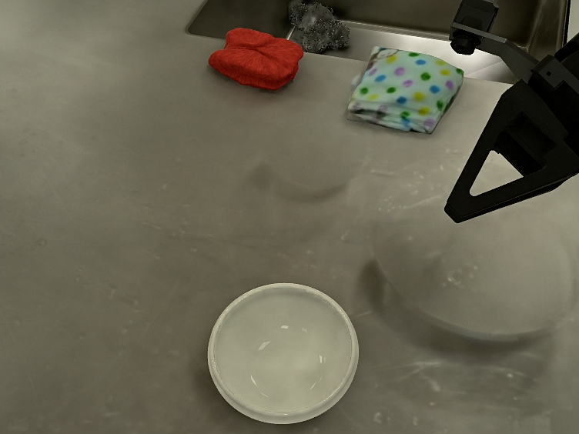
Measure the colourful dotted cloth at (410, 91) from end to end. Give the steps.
Real span: about 11.3 cm
Edge pixels: (360, 81), (454, 100)
Apparent span = sqrt((454 - 360)^2 + (100 - 81)^2) = 96 px
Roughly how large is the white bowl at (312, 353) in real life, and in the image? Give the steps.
Real span: about 12.1 cm
Edge pixels: (207, 353), (358, 353)
Apparent span = 358 - 207 = 151 px
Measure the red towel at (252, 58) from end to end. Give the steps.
Real span: about 9.9 cm
Edge pixels: (222, 49), (297, 72)
Apparent span = sqrt((297 - 222)^2 + (72 - 49)^2) = 78 px
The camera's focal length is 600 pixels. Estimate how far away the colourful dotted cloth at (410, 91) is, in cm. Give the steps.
Depth = focal length * real span / apparent span = 600 * 11.3 / 96 = 70.6 cm
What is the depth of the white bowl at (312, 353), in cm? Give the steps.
Depth = focal length * real span / apparent span = 600 * 12.1 / 151 = 48.1 cm
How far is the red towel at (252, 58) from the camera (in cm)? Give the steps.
Depth = focal length * real span / apparent span = 600 * 9.9 / 78 = 76.2 cm
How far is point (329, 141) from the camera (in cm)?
70.0
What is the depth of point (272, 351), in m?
0.535
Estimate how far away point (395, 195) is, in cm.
64.5
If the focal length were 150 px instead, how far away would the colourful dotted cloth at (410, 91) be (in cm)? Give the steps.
Depth = focal length * real span / apparent span = 150 * 11.3 / 96 = 17.7 cm
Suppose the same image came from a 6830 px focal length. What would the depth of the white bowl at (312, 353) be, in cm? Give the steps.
Depth = focal length * real span / apparent span = 6830 * 12.1 / 151 = 547.3 cm
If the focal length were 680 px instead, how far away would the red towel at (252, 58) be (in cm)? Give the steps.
Depth = focal length * real span / apparent span = 680 * 9.9 / 78 = 86.3 cm
